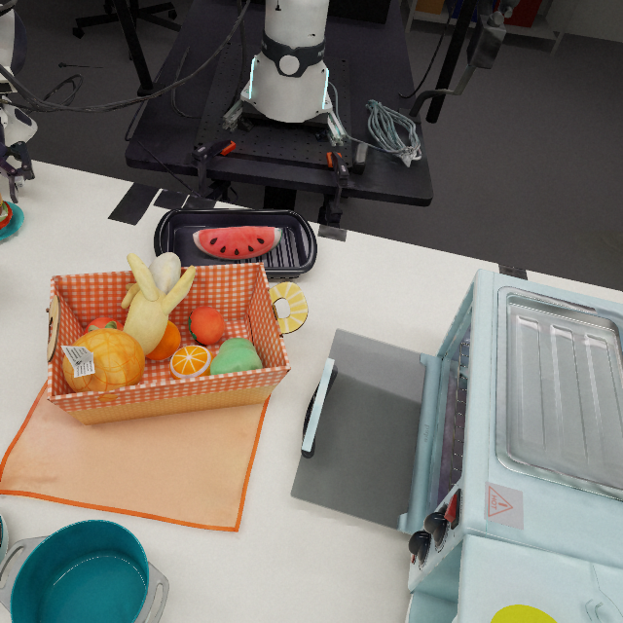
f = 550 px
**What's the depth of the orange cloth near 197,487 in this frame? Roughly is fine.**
~63 centimeters

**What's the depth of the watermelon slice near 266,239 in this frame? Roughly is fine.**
~85 centimeters

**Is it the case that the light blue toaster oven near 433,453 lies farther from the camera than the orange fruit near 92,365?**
yes

